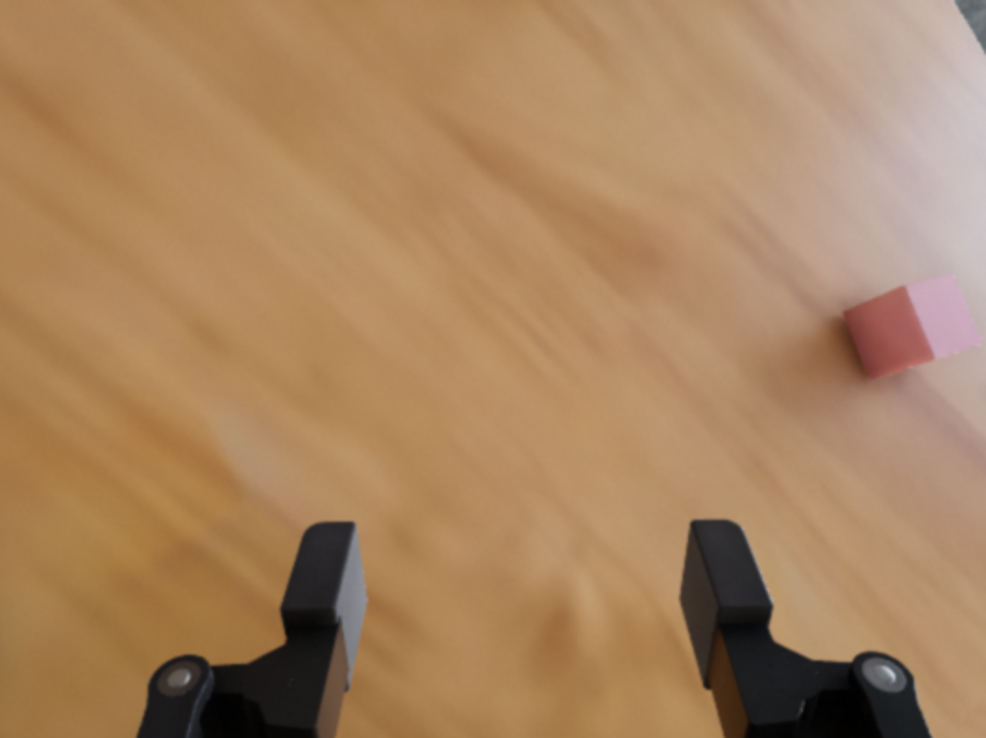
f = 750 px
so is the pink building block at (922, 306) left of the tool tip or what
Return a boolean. false
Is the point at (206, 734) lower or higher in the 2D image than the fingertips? lower
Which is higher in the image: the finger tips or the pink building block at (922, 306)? the pink building block at (922, 306)
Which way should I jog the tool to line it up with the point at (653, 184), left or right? right
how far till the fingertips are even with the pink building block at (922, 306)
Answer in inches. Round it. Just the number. 7
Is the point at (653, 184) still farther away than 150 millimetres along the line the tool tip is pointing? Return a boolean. true
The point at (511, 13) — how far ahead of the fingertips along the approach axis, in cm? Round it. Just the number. 23
